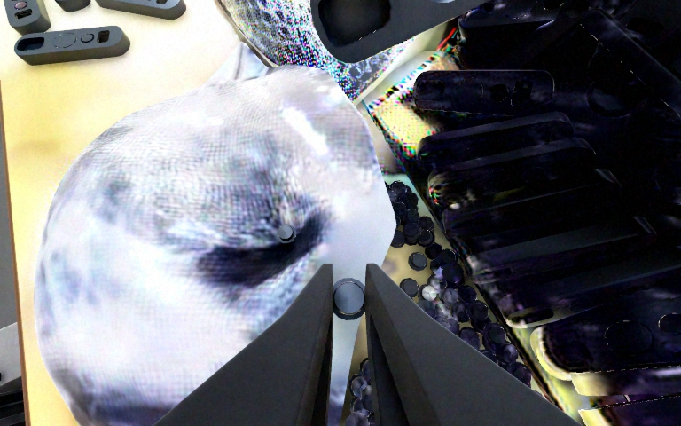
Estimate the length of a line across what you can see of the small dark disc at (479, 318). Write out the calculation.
True size ≈ 1.8 cm
Edges: (474, 300), (483, 330)
Apparent size = √((483 − 474)² + (330 − 300)²) = 31 px
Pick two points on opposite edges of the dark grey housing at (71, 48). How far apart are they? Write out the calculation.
True size ≈ 3.0 cm
Edges: (70, 29), (73, 61)
Apparent size = √((73 − 70)² + (61 − 29)²) = 32 px
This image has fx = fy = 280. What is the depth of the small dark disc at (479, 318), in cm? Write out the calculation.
Distance from the camera = focal length × true size ÷ apparent size = 280 × 1.8 ÷ 31 = 16.3 cm
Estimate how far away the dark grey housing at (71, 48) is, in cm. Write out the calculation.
Distance from the camera = focal length × true size ÷ apparent size = 280 × 3.0 ÷ 32 = 26.2 cm
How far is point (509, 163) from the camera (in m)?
0.166
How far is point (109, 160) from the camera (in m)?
0.161
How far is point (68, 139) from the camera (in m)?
0.223
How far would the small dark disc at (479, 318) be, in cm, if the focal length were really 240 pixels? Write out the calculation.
Distance from the camera = focal length × true size ÷ apparent size = 240 × 1.8 ÷ 31 = 13.9 cm
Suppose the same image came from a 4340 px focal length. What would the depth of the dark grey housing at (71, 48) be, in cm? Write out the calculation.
Distance from the camera = focal length × true size ÷ apparent size = 4340 × 3.0 ÷ 32 = 406.9 cm
